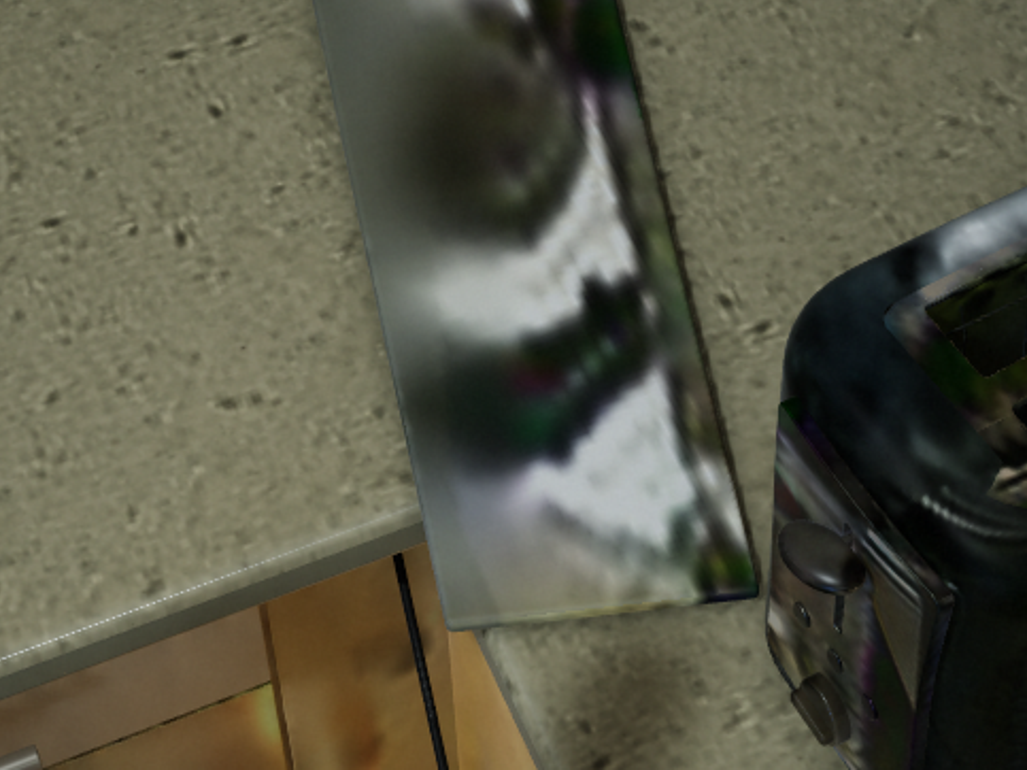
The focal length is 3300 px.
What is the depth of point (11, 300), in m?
1.376
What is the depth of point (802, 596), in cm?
119.6
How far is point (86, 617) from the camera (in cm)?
128.7
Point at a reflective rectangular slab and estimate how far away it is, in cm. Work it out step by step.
Location: (462, 128)
Endpoints: (372, 278), (667, 215)
Span in pixels = sqrt((667 - 372)**2 + (278 - 215)**2) = 302 px
Physical span ~ 12.7 cm
Distance from the camera = focal length * physical span / span in pixels = 3300 * 12.7 / 302 = 138.8 cm
